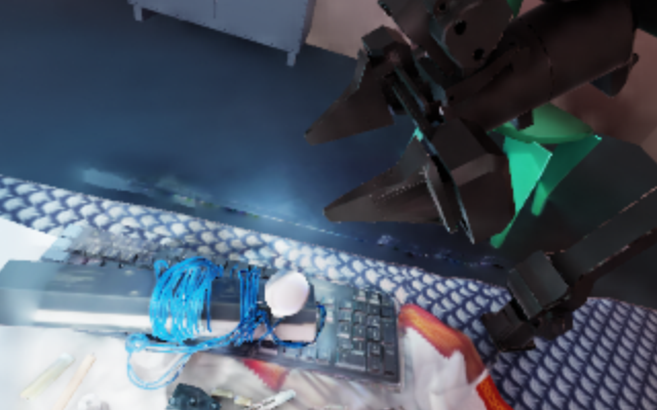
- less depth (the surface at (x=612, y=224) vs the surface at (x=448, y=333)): surface at (x=612, y=224)
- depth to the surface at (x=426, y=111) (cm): 24.0
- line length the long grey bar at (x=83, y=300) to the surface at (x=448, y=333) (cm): 46.2
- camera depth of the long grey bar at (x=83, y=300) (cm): 37.1
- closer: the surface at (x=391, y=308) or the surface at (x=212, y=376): surface at (x=212, y=376)
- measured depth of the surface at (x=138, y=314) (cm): 38.0
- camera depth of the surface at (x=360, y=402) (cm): 43.3
